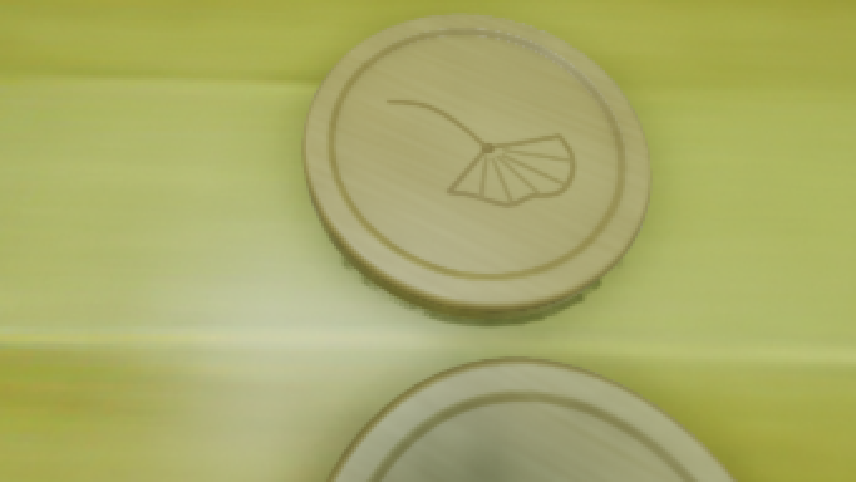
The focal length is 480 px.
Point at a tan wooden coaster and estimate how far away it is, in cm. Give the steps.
Position in the image: (545, 199)
Edges: (303, 166), (649, 166)
Span in pixels = 649 - 303 = 346 px
Actual span ~ 7.4 cm
Depth = focal length * actual span / span in pixels = 480 * 7.4 / 346 = 10.3 cm
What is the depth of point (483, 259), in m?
0.095
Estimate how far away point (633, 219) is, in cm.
9.8
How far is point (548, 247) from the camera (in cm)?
9.6
